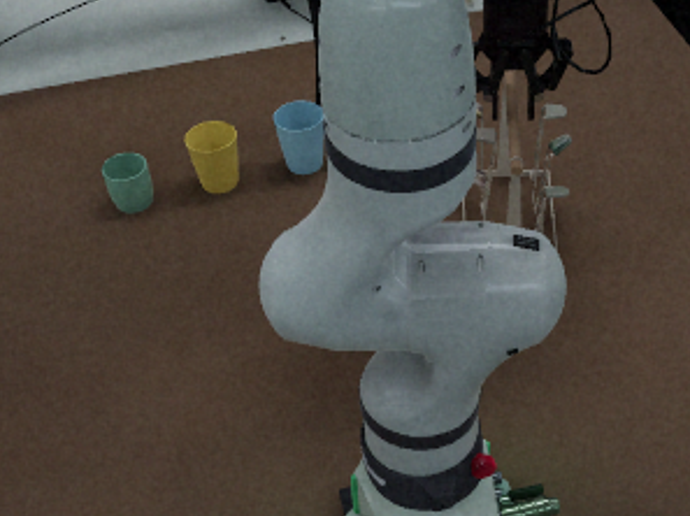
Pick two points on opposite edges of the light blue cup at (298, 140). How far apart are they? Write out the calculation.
Physical size ≈ 10.7 cm
Endpoints: (298, 100), (298, 174)
Size in the image = 174 − 100 = 74 px
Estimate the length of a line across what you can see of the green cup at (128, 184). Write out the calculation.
Physical size ≈ 8.8 cm
Endpoints: (121, 153), (135, 211)
Size in the image = √((135 − 121)² + (211 − 153)²) = 60 px
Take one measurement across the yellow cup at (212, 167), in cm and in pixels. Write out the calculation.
Physical size ≈ 10.3 cm
Endpoints: (210, 121), (214, 192)
Size in the image = √((214 − 210)² + (192 − 121)²) = 71 px
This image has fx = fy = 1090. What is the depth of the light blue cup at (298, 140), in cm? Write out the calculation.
Depth = focal length × physical size ÷ size in the image = 1090 × 10.7 ÷ 74 = 157.6 cm
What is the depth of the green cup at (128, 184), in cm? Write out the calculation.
Depth = focal length × physical size ÷ size in the image = 1090 × 8.8 ÷ 60 = 159.9 cm
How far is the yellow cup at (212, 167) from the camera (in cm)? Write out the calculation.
Depth = focal length × physical size ÷ size in the image = 1090 × 10.3 ÷ 71 = 158.1 cm
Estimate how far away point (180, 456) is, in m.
1.26
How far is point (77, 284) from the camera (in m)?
1.47
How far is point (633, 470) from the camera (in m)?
1.22
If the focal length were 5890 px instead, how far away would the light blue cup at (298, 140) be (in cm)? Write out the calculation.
Depth = focal length × physical size ÷ size in the image = 5890 × 10.7 ÷ 74 = 851.7 cm
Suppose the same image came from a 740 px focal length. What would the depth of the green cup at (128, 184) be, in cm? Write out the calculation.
Depth = focal length × physical size ÷ size in the image = 740 × 8.8 ÷ 60 = 108.5 cm
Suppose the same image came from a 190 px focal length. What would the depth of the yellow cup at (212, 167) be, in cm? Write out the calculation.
Depth = focal length × physical size ÷ size in the image = 190 × 10.3 ÷ 71 = 27.6 cm
